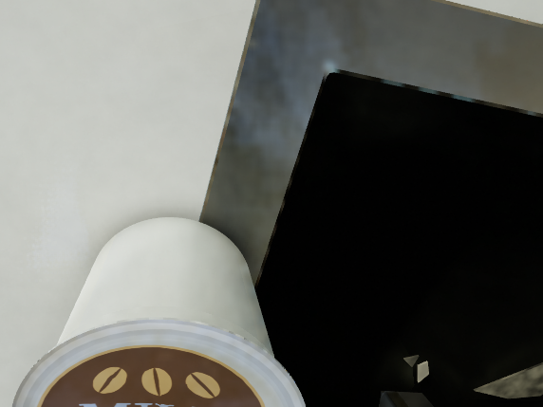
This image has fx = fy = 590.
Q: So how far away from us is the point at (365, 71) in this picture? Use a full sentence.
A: From the lens, the point at (365, 71) is about 12.2 centimeters away.
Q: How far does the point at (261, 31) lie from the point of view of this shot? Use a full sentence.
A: In this image, the depth of the point at (261, 31) is roughly 11.4 centimeters.
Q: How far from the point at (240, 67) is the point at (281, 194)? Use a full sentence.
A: The distance from the point at (281, 194) to the point at (240, 67) is 3.0 centimeters.
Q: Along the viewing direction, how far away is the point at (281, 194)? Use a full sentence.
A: The point at (281, 194) sits 13.2 centimeters from the camera.
